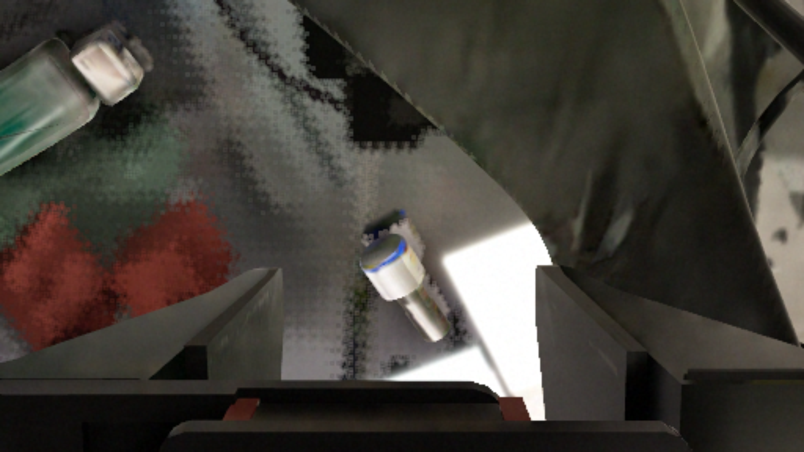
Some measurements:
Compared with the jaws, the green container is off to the left.
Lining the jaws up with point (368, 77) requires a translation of 1.2 cm to the left and 5.1 cm up.
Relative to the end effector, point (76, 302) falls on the left.
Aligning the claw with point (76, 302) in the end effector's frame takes 10.6 cm to the left and 1.9 cm down.
